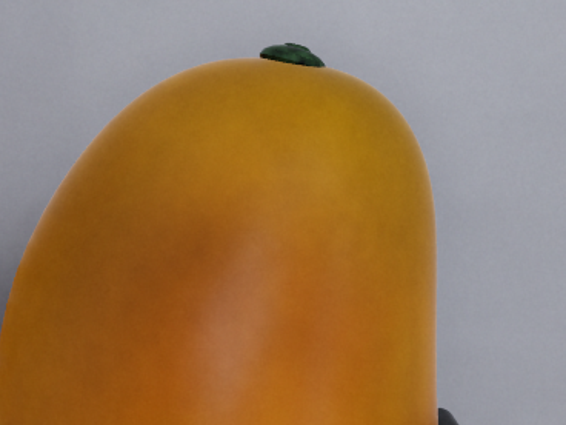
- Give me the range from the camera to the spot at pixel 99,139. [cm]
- 15.6 centimetres
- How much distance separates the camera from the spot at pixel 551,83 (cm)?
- 22.7 centimetres
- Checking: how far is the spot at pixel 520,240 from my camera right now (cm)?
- 23.0 centimetres
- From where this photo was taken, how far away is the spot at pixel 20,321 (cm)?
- 14.9 centimetres
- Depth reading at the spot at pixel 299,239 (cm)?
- 14.5 centimetres
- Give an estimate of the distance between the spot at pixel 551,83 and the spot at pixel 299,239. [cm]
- 9.8 centimetres
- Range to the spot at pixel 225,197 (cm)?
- 14.5 centimetres
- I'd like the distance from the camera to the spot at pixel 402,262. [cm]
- 15.3 centimetres
